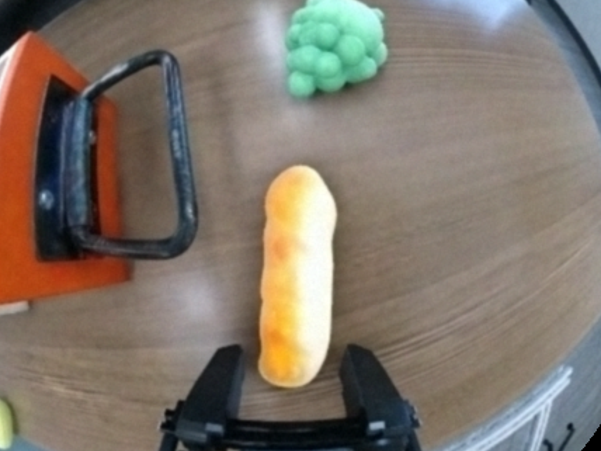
To aim the arm at the surface at [407, 260], jog it 6.0 cm to the right and 3.9 cm up.
The lateral shift required before the jaws line up with the green toy grapes is 3.0 cm to the right.
Relative to the jaws, the side-to-side position of the surface at [83, 136] is 9.6 cm to the left.
The along-axis distance from the fingertips to the green toy grapes works out to 4.6 cm.
